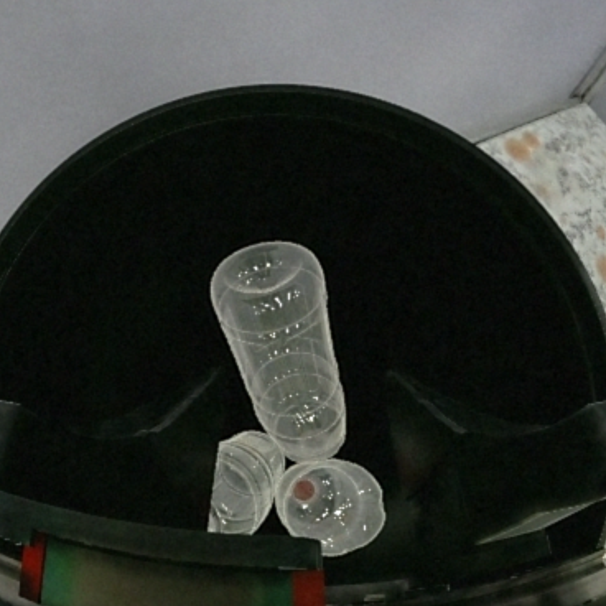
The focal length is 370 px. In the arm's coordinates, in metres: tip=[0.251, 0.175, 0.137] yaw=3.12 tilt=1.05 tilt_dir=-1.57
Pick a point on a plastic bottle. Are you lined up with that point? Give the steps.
Plastic bottle: at (289, 290)
Spot straight below the gripper: (306, 376)
Offset right in the image ≈ -0.007 m
Offset up in the image ≈ 0.036 m
Image right, in the arm's axes = (cos(yaw), sin(yaw)) = (cos(3.12), sin(3.12)) = (-1.000, 0.022)
Image up, in the arm's axes = (-sin(yaw), cos(yaw)) = (-0.022, -1.000)
Move = offset right · image right + offset up · image up = -0.007 · (-1.000, 0.022) + 0.036 · (-0.022, -1.000) = (0.006, -0.036) m
Goal = tip + move = (0.251, 0.175) + (0.006, -0.036) = (0.257, 0.139) m
Distance to move = √(0.006² + (-0.036)²) = 0.036 m
Lined up (within 0.02 m)? 0.036 ≥ 0.02, so no
